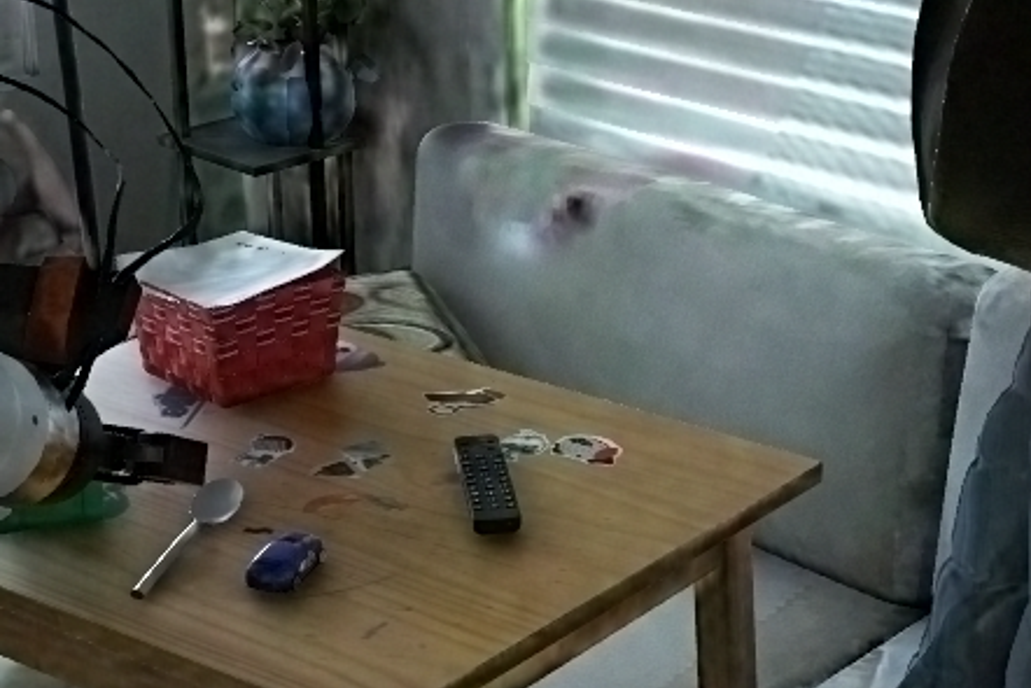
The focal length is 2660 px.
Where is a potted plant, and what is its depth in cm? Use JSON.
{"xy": [276, 96], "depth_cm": 365.8}
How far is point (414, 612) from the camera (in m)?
1.75
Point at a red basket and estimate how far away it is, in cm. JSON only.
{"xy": [222, 348], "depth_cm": 204.0}
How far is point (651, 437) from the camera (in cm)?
202.4
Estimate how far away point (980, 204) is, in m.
1.21
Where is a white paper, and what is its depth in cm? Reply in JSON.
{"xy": [180, 276], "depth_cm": 211.0}
